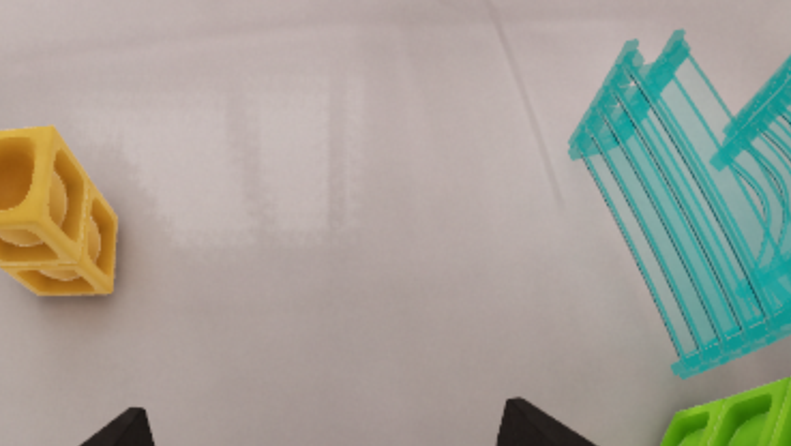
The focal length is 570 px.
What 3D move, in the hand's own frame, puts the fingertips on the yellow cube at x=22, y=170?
Left by 12.3 centimeters, up by 0.6 centimeters, forward by 12.8 centimeters.
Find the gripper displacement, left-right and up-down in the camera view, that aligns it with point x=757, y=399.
Right by 17.2 centimeters, down by 6.3 centimeters.
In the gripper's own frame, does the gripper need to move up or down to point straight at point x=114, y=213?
Down.
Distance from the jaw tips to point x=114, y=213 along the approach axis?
18.4 centimeters.
